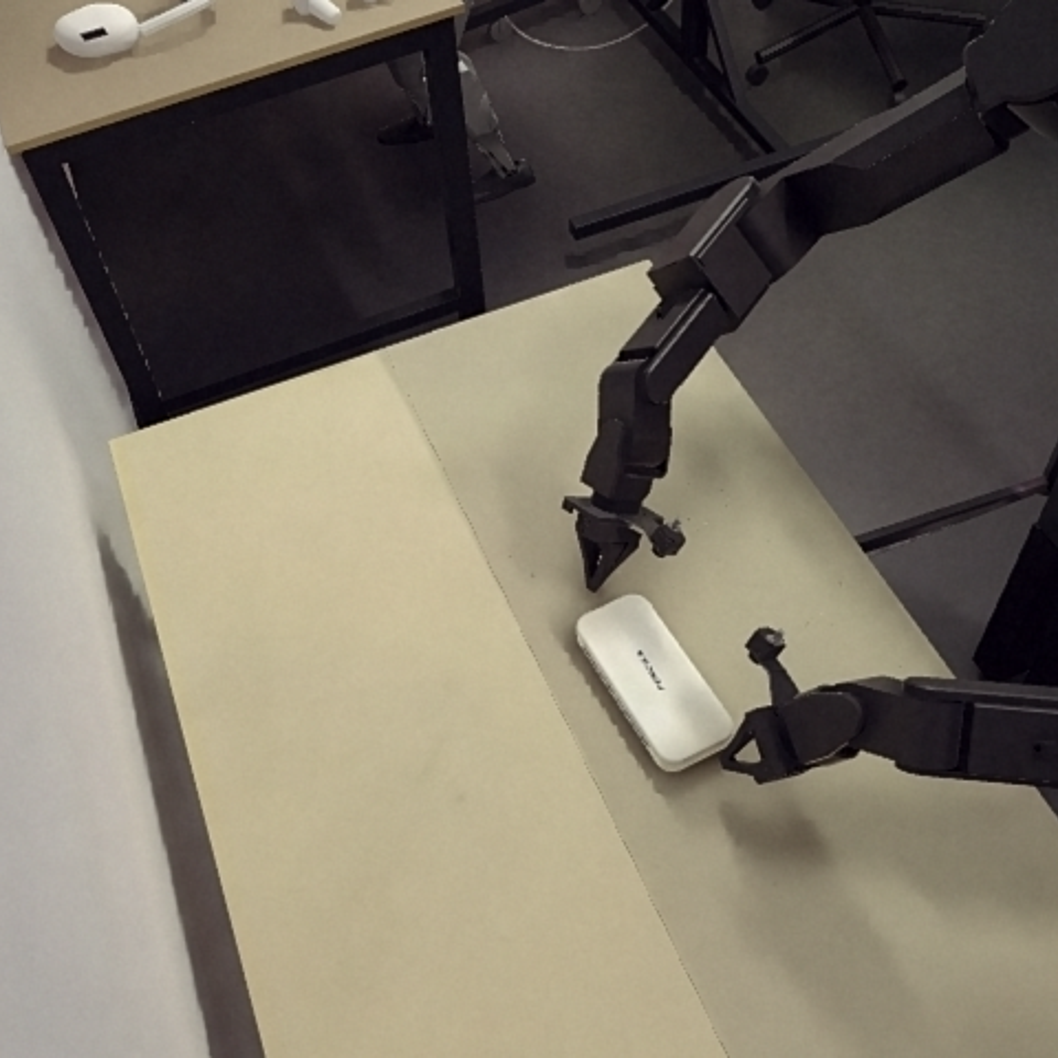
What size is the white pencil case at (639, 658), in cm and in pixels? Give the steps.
True span ≈ 20.2 cm
Opposite edges: (604, 606), (705, 757)
Apparent span = sqrt((705 - 604)^2 + (757 - 606)^2) = 182 px
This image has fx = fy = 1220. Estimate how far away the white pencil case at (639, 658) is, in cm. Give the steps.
Depth = focal length * true span / apparent span = 1220 * 20.2 / 182 = 135.4 cm
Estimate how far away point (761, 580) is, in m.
1.380
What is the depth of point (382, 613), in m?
1.409
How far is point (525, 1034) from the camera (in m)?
1.115
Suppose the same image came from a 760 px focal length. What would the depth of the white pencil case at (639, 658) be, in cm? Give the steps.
Depth = focal length * true span / apparent span = 760 * 20.2 / 182 = 84.4 cm
